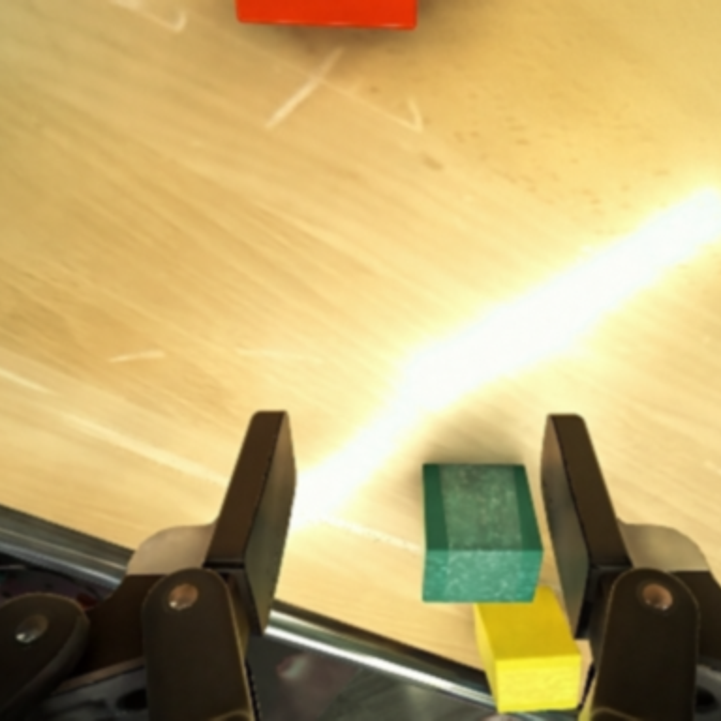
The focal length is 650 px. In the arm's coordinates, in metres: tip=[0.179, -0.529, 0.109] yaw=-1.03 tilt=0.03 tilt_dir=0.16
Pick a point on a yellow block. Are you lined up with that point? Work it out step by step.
Yellow block: at (526, 665)
Where the gripper would land: (416, 284)
Gap right in the image: about 0.041 m
Gap up in the image: about -0.147 m
Image right, in the arm's axes = (cos(yaw), sin(yaw)) = (cos(-1.03), sin(-1.03)) = (0.515, -0.857)
Image up, in the arm's axes = (-sin(yaw), cos(yaw)) = (0.857, 0.515)
Move = gap right * image right + gap up * image up = 0.041 * (0.515, -0.857) + (-0.147) * (0.857, 0.515) = (-0.105, -0.111) m
New position = tip + move = (0.179, -0.529) + (-0.105, -0.111) = (0.074, -0.640) m
Distance to move = sqrt((-0.105)^2 + (-0.111)^2) = 0.153 m
Lined up (within 0.02 m)? 0.153 >= 0.02, so no
